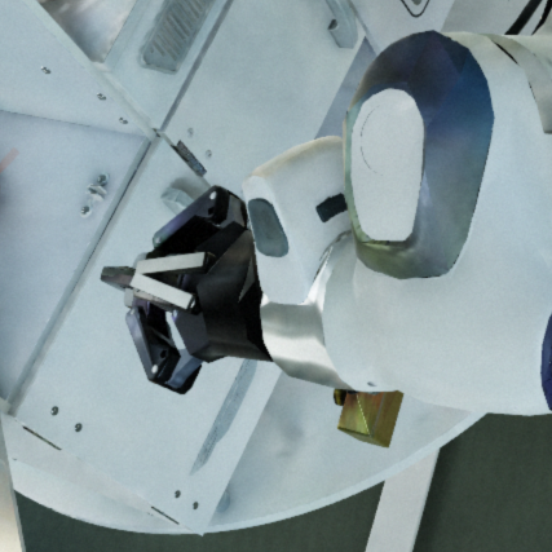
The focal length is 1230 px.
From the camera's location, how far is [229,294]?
67.0 centimetres

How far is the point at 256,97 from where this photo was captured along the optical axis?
1.087m

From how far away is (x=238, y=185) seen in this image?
3.578 feet

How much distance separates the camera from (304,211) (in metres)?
0.619

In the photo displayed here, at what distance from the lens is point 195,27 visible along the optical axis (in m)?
1.002

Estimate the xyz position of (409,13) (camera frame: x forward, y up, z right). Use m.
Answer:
(1.261, 0.264, 0.135)

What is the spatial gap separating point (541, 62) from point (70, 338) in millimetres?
497

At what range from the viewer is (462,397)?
1.853 ft

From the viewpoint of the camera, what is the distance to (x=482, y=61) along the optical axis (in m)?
0.545

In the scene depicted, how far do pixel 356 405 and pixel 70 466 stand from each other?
0.456 metres

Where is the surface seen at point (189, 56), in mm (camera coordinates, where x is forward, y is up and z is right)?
(1007, 176, -70)

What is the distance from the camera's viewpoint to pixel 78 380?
97.0 cm

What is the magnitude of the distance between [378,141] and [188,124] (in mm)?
480

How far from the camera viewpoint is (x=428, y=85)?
54.1 centimetres

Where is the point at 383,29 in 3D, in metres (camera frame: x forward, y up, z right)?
(1.228, 0.242, 0.106)

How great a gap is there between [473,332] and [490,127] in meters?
0.090
